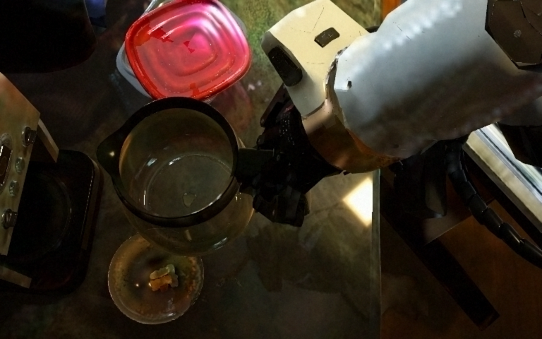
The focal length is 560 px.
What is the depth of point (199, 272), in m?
0.738
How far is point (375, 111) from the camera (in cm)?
34.0
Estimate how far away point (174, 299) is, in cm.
74.8
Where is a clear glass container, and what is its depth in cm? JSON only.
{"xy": [198, 211], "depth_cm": 52.6}
